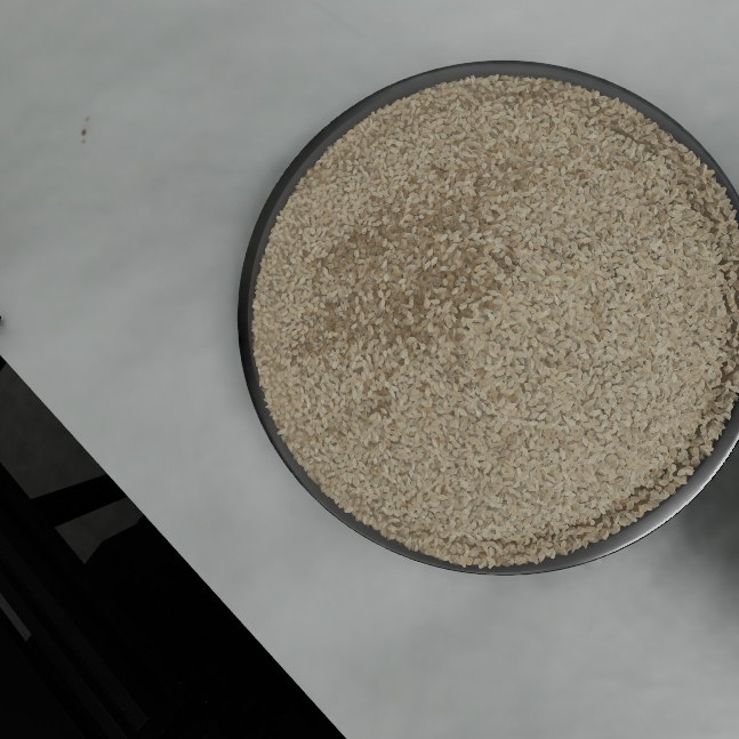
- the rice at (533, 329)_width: 21.4 cm.
